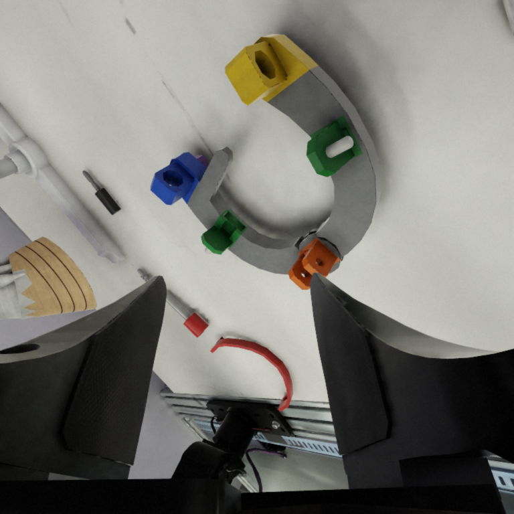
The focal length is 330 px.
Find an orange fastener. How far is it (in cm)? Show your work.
Pixel: (321, 253)
Endpoints: (295, 283), (329, 250)
Span in pixels = sqrt((329 - 295)^2 + (283 - 250)^2) = 47 px
True span ≈ 3.7 cm
Distance = focal length * true span / span in pixels = 330 * 3.7 / 47 = 26.0 cm
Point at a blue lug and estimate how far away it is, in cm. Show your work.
Pixel: (180, 178)
Endpoints: (158, 197), (184, 169)
Span in pixels = sqrt((184 - 158)^2 + (197 - 169)^2) = 38 px
True span ≈ 3.4 cm
Distance = focal length * true span / span in pixels = 330 * 3.4 / 38 = 29.5 cm
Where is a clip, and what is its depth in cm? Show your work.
Pixel: (322, 148)
Endpoints: (318, 133), (342, 165)
Span in pixels = sqrt((342 - 318)^2 + (165 - 133)^2) = 40 px
True span ≈ 2.5 cm
Distance = focal length * true span / span in pixels = 330 * 2.5 / 40 = 20.6 cm
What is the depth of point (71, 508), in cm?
2.7
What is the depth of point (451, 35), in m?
0.18
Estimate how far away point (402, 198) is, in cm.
24.3
